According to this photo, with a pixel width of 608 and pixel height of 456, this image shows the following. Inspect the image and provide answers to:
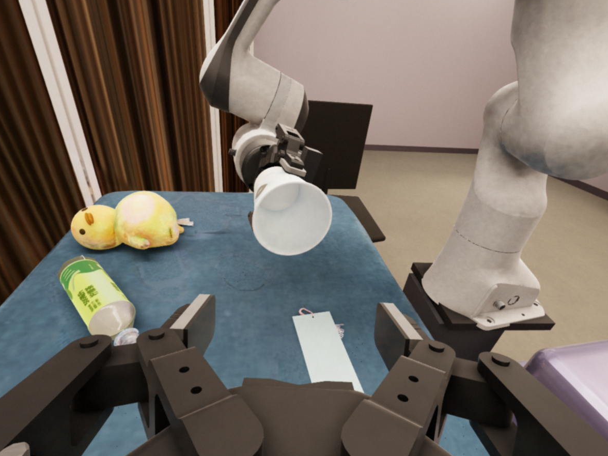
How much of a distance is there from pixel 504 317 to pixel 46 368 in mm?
646

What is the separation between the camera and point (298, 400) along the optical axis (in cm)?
7.5

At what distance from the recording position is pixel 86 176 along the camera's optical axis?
102.1 centimetres

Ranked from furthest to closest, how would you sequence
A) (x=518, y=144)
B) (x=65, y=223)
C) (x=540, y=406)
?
(x=65, y=223) → (x=518, y=144) → (x=540, y=406)

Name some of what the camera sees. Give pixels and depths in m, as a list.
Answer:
- paper tag (329, 348): 0.464 m
- yellow plush toy (149, 211): 0.583 m
- clear bottle (102, 299): 0.426 m

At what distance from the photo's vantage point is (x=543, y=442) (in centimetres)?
7.0

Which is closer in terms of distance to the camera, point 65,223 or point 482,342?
point 482,342

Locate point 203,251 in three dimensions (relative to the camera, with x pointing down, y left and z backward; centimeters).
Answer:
(5.2, 22.3, -64.3)

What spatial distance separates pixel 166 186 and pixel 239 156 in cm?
99.0

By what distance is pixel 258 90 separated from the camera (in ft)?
1.48

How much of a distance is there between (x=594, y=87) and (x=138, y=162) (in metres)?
1.28

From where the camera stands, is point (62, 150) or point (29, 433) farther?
point (62, 150)

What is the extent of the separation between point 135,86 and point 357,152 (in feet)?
3.37

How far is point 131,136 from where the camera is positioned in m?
1.09

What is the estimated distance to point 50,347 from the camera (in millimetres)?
420

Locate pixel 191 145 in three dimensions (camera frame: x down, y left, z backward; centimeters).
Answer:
(-36.9, 50.4, -130.2)

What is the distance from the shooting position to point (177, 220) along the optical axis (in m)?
0.72

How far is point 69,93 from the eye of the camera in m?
0.89
